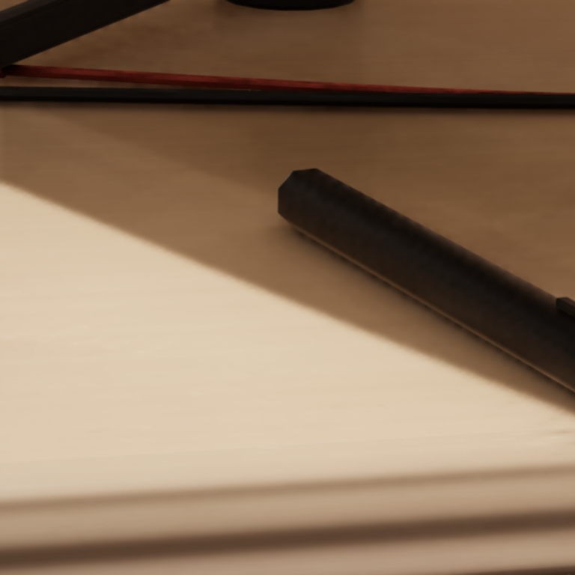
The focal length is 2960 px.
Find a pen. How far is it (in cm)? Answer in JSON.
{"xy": [540, 329], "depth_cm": 59.1}
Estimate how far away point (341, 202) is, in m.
0.67
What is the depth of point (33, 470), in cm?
54.1
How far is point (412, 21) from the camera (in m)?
0.92
